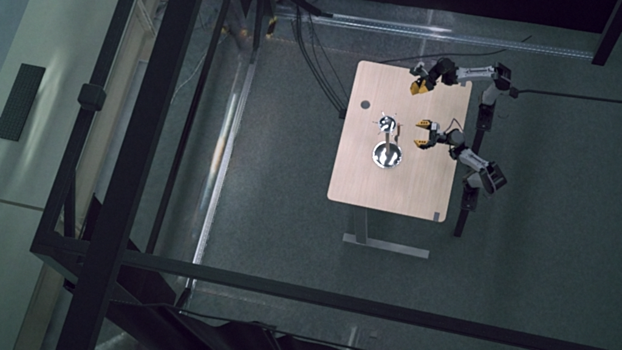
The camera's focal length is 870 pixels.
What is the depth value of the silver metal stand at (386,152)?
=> Maybe 4.4 meters.
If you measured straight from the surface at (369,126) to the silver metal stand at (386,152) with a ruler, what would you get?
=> Looks like 0.2 meters.
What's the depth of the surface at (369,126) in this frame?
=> Looks like 4.5 meters.
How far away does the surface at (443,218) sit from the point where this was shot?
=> Looks like 4.3 meters.
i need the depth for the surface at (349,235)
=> 5.0 meters from the camera.
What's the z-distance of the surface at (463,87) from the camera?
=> Somewhere near 4.5 meters.
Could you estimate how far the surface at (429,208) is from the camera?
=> 4.3 meters.
